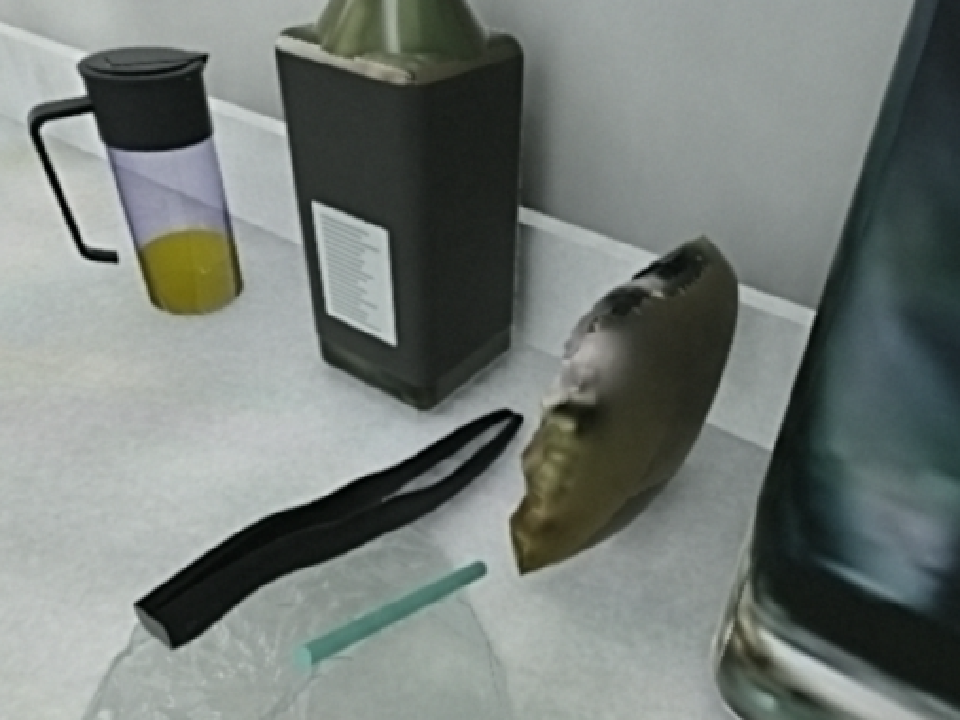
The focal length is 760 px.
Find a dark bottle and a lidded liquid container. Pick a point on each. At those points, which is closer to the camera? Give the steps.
Dark bottle: at (383, 186), depth ~ 42.0 cm
Lidded liquid container: at (182, 190), depth ~ 52.8 cm
Comparison: 42.0 < 52.8
Closer: dark bottle
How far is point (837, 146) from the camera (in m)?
0.416
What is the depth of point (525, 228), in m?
0.536
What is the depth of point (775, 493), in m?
0.274
